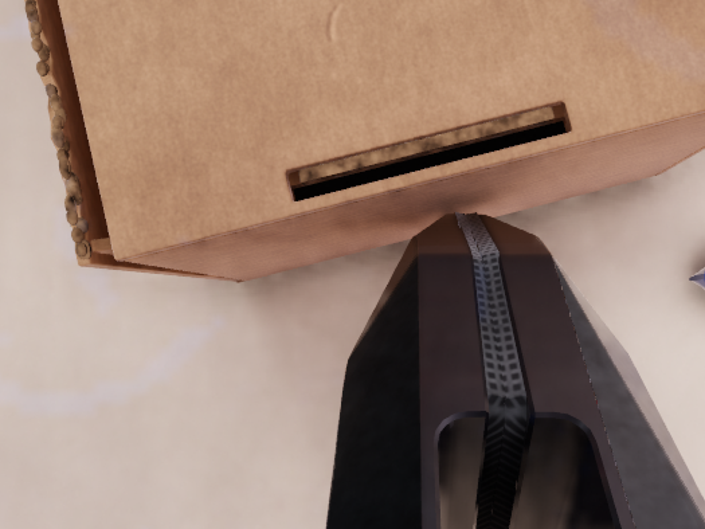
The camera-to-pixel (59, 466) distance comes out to 137 millimetres.
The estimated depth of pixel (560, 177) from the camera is 96 millimetres.
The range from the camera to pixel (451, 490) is 63 millimetres.
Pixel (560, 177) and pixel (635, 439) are 55 millimetres apart.
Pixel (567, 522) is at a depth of 60 millimetres.
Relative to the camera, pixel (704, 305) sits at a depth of 121 millimetres.
